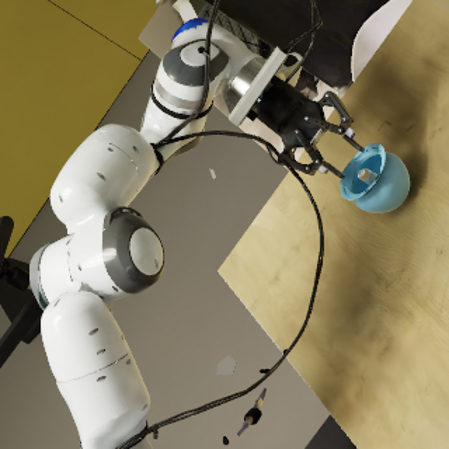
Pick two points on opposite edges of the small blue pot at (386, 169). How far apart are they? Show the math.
Real size: about 9.9 cm
Edge pixels: (359, 207), (394, 154)
Size in pixels = sqrt((394 - 359)^2 + (207 - 154)^2) = 64 px
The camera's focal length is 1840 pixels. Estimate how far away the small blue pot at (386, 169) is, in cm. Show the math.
Depth = focal length * real size / size in pixels = 1840 * 9.9 / 64 = 284.6 cm
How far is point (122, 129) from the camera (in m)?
2.69
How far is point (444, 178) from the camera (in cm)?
282.8
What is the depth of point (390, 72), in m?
3.11
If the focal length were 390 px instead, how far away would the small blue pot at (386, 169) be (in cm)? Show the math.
Depth = focal length * real size / size in pixels = 390 * 9.9 / 64 = 60.3 cm
